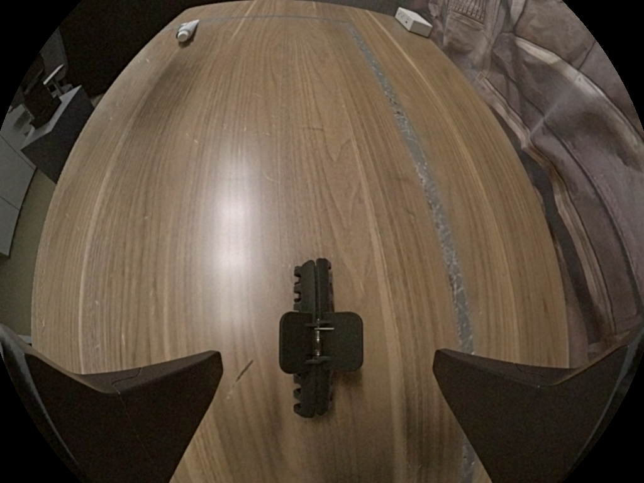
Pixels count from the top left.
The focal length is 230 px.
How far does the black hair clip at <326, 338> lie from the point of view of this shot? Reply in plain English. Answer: From the lens, the black hair clip at <326, 338> is about 12.6 cm away.
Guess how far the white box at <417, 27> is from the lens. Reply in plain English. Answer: The distance from the camera to the white box at <417, 27> is 42.2 cm.
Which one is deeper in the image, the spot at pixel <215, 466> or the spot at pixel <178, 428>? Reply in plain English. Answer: Of the spot at pixel <178, 428> and the spot at pixel <215, 466>, the more remote from the camera is the spot at pixel <215, 466>.
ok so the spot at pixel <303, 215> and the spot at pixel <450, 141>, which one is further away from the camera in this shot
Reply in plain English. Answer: When the spot at pixel <303, 215> and the spot at pixel <450, 141> are compared by camera distance, the farther is the spot at pixel <450, 141>.
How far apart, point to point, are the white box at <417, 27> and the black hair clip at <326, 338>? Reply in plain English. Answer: From the white box at <417, 27> to the black hair clip at <326, 338> it is 76.2 cm.
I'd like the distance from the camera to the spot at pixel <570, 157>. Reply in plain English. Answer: The depth of the spot at pixel <570, 157> is 19.2 cm.
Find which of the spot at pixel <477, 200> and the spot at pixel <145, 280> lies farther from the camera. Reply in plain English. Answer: Between the spot at pixel <145, 280> and the spot at pixel <477, 200>, the one that lies farther from the camera is the spot at pixel <477, 200>.
